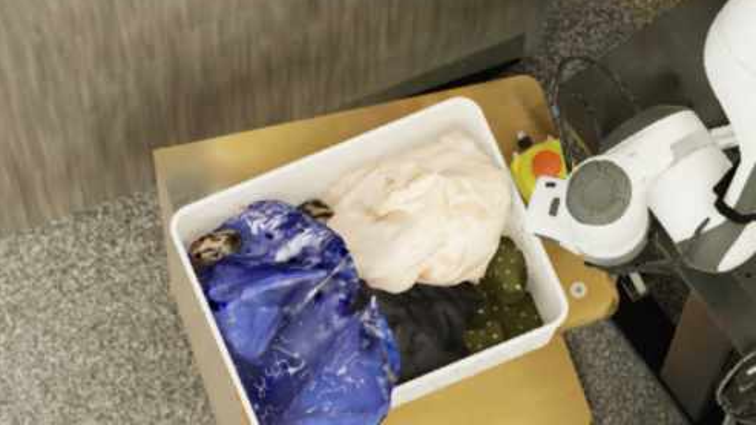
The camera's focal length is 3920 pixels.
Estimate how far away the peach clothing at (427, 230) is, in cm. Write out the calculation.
Actual size: about 16.9 cm
Opposite edges: (398, 151), (448, 285)
Size in pixels = sqrt((448 - 398)^2 + (285 - 151)^2) = 143 px
Distance = focal length * actual size / size in pixels = 3920 * 16.9 / 143 = 463.3 cm
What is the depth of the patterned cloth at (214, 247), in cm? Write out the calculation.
Actual size: about 6.0 cm
Opposite edges: (193, 261), (237, 232)
Size in pixels = sqrt((237 - 193)^2 + (261 - 232)^2) = 53 px
Distance = focal length * actual size / size in pixels = 3920 * 6.0 / 53 = 443.8 cm
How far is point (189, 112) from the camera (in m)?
5.047
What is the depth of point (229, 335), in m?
4.382
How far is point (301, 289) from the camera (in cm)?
435.4
